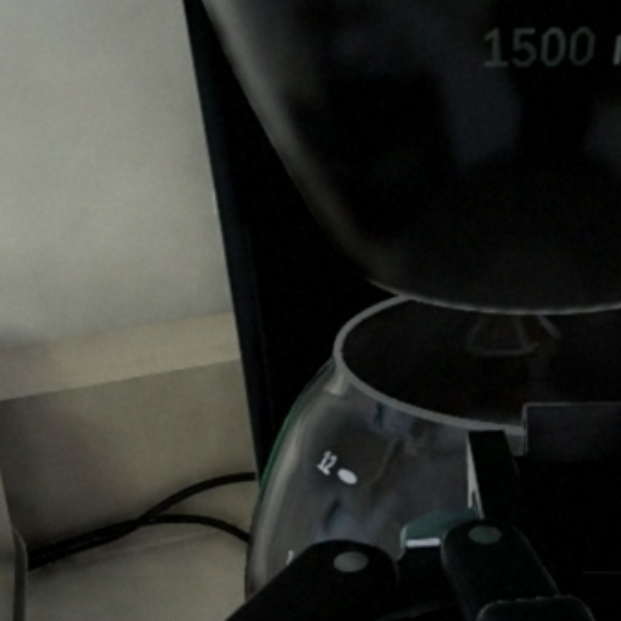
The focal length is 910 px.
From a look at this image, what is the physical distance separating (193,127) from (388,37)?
0.30 meters

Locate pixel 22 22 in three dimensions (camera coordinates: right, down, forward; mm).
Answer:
(-132, -131, 443)

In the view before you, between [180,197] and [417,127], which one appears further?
[180,197]

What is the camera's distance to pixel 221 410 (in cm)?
47.5

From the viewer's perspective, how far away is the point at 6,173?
0.47 m

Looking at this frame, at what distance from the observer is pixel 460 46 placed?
182mm

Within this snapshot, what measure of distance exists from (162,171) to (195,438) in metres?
0.14

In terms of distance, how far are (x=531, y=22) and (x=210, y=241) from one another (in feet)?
1.13

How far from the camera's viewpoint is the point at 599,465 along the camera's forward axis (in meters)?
0.16

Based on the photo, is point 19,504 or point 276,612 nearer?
point 276,612

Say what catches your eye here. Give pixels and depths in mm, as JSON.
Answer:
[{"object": "black power cord", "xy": [41, 553], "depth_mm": 469}]

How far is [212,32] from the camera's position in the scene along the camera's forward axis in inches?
10.84

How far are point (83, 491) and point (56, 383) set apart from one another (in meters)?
0.06

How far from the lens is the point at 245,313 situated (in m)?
0.30

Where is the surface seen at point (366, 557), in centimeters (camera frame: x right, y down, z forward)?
(0.7, 3.3, 11.6)

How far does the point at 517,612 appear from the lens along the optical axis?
0.312 ft

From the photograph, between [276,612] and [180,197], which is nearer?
[276,612]

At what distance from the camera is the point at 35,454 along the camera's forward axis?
1.496 feet
